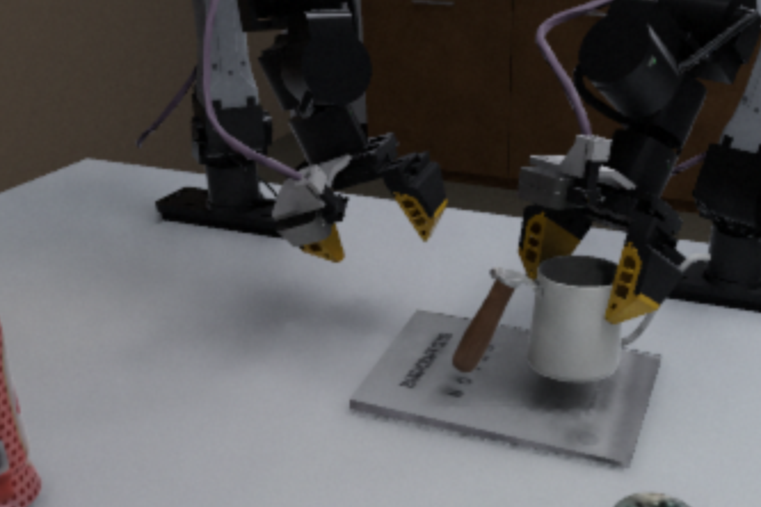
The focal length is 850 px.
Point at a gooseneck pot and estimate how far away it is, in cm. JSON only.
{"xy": [563, 300], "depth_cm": 66.0}
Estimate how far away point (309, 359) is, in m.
0.793
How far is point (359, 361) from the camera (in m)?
0.792
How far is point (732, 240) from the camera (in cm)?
87.6
